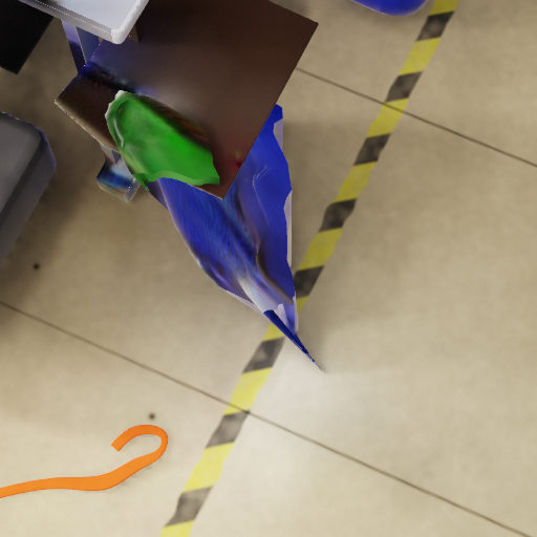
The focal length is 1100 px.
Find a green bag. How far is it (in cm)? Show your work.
Position in the image: (159, 150)
Endpoints: (119, 151), (202, 127)
Apparent size = sqrt((202 - 119)**2 + (151 - 127)**2) = 86 px
Physical size ~ 14.3 cm
Depth = focal length * physical size / apparent size = 1100 * 14.3 / 86 = 182.9 cm
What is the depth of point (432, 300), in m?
2.45
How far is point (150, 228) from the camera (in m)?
2.49
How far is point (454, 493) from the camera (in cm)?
231.7
